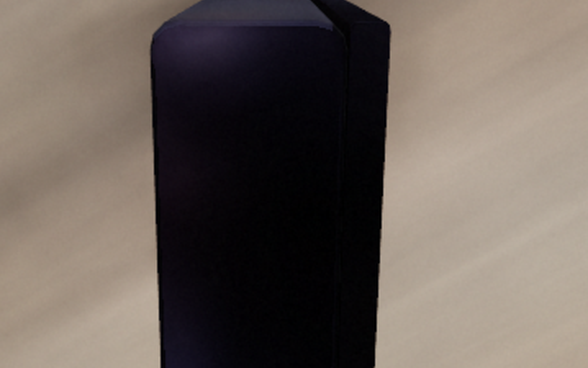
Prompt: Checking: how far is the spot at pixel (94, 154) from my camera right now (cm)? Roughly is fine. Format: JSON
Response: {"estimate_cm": 23}

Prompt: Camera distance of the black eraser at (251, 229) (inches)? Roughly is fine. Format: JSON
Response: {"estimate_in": 4}

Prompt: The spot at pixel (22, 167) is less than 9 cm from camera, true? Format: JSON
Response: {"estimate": false}

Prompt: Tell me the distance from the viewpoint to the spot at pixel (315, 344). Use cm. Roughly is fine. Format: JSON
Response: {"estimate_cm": 9}

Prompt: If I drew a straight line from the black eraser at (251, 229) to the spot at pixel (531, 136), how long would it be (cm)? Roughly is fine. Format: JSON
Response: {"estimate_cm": 15}

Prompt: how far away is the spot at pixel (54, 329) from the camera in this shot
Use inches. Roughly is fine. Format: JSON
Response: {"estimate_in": 9}

